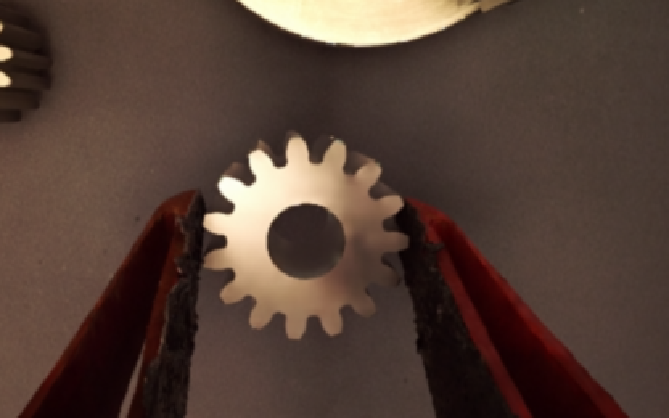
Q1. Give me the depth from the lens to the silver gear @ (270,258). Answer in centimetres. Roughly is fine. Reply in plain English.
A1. The silver gear @ (270,258) is at a depth of 9 centimetres.

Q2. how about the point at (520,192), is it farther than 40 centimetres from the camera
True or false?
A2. false

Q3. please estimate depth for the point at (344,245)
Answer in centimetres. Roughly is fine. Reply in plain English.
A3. The range from the camera to the point at (344,245) is 9 centimetres.

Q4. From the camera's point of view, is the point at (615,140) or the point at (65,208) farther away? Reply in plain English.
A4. Looking at the point at (65,208) and the point at (615,140), the one further back is the point at (615,140).

